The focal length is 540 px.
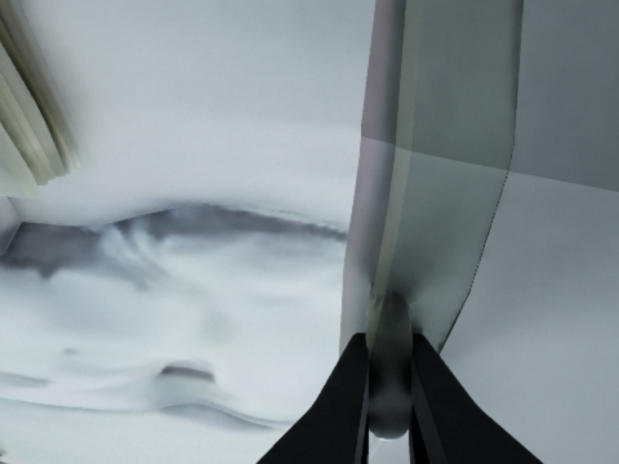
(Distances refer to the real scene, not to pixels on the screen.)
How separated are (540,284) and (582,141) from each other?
0.101 ft

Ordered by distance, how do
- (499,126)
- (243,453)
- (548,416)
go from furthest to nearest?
(243,453) > (548,416) > (499,126)

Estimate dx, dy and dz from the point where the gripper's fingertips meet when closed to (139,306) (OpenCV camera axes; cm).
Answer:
(-13.5, 2.5, 26.6)

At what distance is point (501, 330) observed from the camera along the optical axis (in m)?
0.118

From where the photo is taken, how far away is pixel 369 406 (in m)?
0.107

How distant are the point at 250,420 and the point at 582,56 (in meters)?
0.521

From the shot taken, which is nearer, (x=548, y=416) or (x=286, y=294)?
(x=548, y=416)

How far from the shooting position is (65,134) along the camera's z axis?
0.311 meters

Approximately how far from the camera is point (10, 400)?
0.586m

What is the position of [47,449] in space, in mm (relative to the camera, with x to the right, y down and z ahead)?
(-321, 266, 683)

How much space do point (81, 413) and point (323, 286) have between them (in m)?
0.363

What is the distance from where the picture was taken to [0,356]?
448 millimetres

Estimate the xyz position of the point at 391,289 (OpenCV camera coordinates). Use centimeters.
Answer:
(1.7, 1.2, 10.9)

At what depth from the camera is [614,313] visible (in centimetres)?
11.2

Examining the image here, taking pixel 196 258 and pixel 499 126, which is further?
pixel 196 258

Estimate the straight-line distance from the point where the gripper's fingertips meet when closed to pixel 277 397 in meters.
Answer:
0.392

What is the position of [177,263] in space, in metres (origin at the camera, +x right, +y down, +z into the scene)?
(-0.085, 0.020, 0.355)

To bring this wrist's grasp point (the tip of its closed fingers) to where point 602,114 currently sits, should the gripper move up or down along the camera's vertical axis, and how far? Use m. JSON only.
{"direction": "up", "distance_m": 0.049}

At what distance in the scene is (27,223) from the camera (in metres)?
0.402

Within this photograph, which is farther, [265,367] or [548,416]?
[265,367]

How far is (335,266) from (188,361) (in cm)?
21.3

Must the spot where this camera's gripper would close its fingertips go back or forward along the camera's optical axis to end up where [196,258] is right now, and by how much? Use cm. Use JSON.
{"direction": "forward", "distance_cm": 23.1}

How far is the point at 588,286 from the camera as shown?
0.110 m

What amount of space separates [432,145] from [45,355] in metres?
0.423

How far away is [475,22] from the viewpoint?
0.096 meters

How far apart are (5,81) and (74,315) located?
0.186m

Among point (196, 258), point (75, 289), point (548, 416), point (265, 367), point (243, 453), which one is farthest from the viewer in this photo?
point (243, 453)
